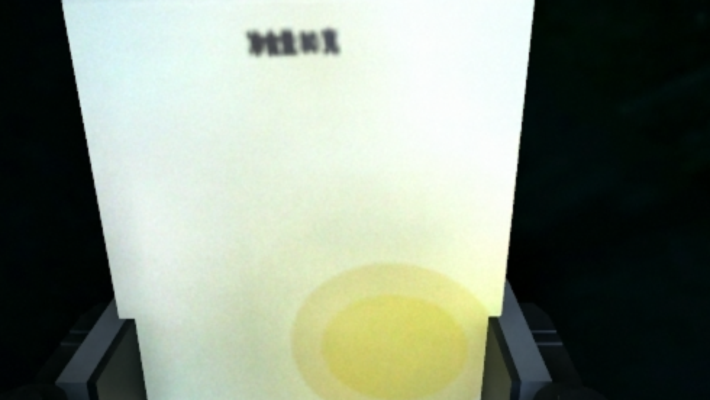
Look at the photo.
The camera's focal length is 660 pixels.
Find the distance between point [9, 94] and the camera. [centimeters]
roughly 16 cm
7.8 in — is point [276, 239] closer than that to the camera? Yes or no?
yes
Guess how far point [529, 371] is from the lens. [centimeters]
roughly 11 cm
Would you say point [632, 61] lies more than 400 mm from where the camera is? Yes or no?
no
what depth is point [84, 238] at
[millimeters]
roughly 176 mm
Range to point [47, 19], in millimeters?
roughly 154 mm
